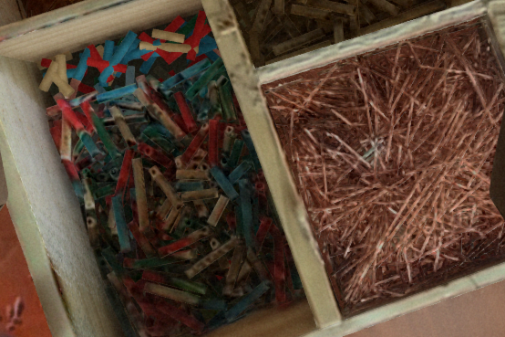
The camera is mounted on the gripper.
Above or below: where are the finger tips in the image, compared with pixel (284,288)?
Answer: Above.
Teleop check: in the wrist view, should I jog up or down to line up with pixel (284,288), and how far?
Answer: Down: 97 millimeters.
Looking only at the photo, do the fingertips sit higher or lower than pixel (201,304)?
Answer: Higher.
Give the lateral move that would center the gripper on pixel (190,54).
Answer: Left: 20 millimeters.
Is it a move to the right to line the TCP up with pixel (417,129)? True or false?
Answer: True.
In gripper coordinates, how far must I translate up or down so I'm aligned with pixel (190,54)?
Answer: Down: 33 millimeters.
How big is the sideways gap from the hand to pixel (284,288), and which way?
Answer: Right: 8 millimeters.
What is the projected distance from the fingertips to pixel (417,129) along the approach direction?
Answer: 73 millimeters.
